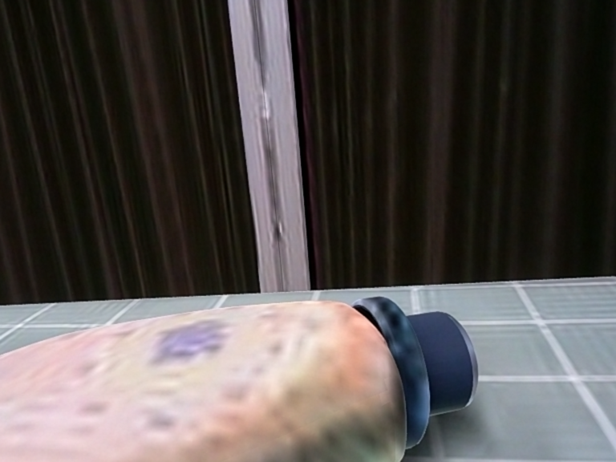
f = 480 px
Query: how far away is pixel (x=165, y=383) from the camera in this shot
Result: approximately 101 mm
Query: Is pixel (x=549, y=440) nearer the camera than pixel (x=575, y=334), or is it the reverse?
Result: pixel (x=549, y=440)
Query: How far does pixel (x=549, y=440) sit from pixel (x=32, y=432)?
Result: approximately 127 mm
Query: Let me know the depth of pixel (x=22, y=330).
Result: approximately 234 mm
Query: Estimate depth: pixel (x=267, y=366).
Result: approximately 105 mm
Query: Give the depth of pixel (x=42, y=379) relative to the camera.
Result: approximately 105 mm
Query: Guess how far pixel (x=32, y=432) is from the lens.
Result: approximately 90 mm
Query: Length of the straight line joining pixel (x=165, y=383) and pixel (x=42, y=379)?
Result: approximately 29 mm
